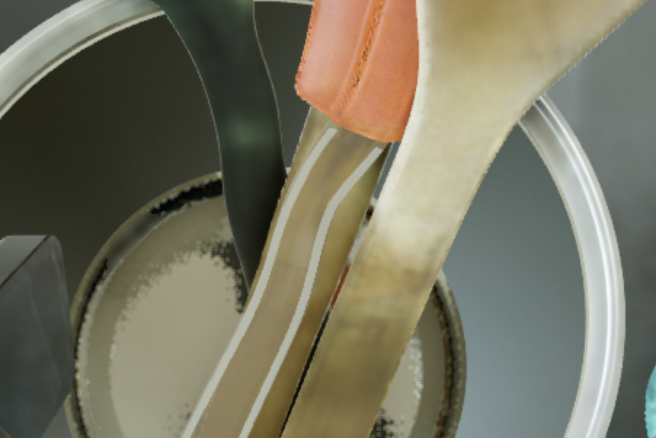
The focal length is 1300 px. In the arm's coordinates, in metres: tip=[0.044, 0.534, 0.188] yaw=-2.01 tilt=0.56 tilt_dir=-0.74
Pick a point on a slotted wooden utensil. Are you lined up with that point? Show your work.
Slotted wooden utensil: at (473, 53)
Where the gripper would land: (341, 355)
Gap right in the picture ~ 0.019 m
Gap up in the picture ~ 0.053 m
Picture right, in the arm's axes = (cos(yaw), sin(yaw)) = (cos(-2.01), sin(-2.01)) = (-0.425, -0.905)
Picture up, in the arm's axes = (-sin(yaw), cos(yaw)) = (0.905, -0.425)
Move = gap right * picture right + gap up * picture up = 0.019 * (-0.425, -0.905) + 0.053 * (0.905, -0.425) = (0.040, -0.040) m
New position = tip + move = (0.044, 0.534) + (0.040, -0.040) = (0.084, 0.494) m
Distance to move = sqrt(0.040**2 + (-0.040)**2) = 0.057 m
Lined up (within 0.02 m)? 0.057 >= 0.02, so no
